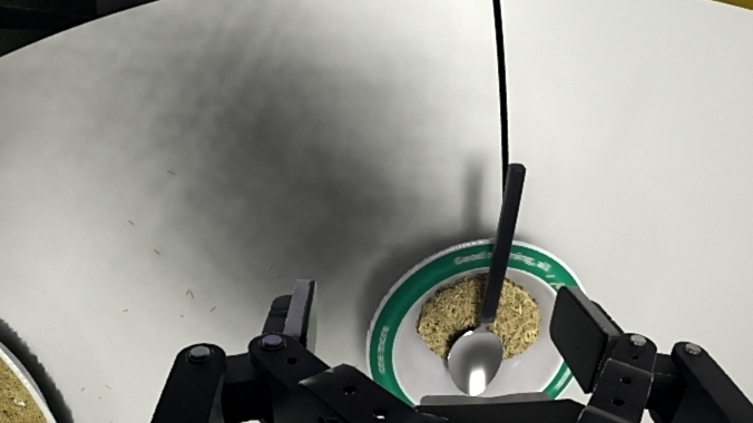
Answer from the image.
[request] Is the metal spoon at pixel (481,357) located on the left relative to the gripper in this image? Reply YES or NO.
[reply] NO
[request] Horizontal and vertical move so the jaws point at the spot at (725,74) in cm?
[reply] 27 right, 11 up
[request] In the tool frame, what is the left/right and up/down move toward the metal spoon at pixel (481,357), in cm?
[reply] 7 right, 13 down
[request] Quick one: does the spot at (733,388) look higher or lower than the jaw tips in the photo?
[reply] lower
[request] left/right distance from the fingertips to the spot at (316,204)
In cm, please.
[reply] 6 left
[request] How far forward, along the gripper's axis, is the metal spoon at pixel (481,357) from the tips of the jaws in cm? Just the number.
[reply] 14
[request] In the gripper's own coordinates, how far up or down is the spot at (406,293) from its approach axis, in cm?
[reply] 5 down
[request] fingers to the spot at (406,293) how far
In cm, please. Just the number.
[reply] 12
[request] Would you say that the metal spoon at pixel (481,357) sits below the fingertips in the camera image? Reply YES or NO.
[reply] YES
